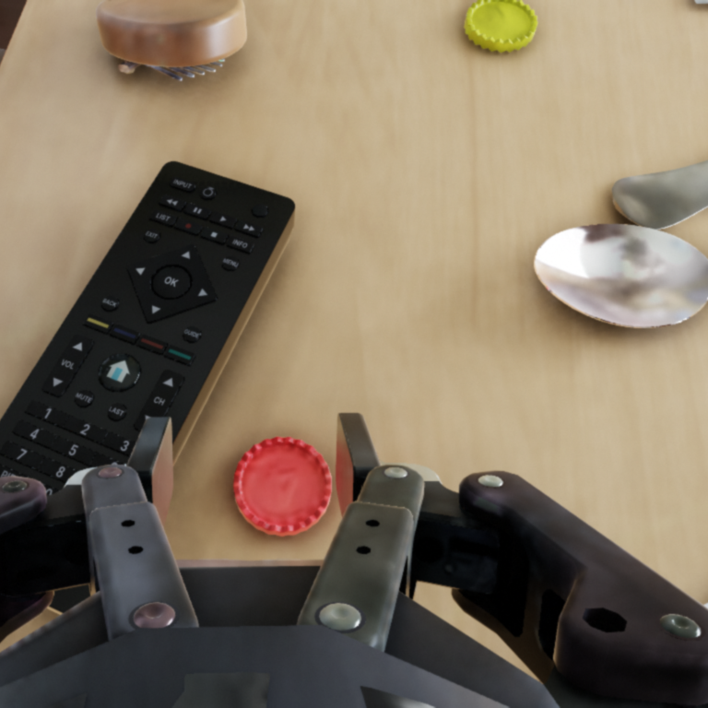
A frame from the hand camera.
to point at the silver spoon how must the gripper move in left right and up down
Answer in metres.
For a straight-on approach to the silver spoon, shift the end effector 0.136 meters right and 0.036 meters up.
How do I reposition the tool tip sideways and up or down so it's aimed at the surface at [639, 276], in metres?
Relative to where the gripper currently aims, the surface at [639, 276] lies 0.145 meters right and 0.033 meters up.
How far is the brown wooden thumb piano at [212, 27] laterally from where the fingertips are, in metres?
Taken left-right from the claw, the brown wooden thumb piano is located 0.018 meters left.
Looking at the image, how far left or right of the fingertips is the yellow disc seen at [488, 29], in metres?
Centering the tool tip on the yellow disc seen at [488, 29] calls for a sideways translation of 0.106 meters right.
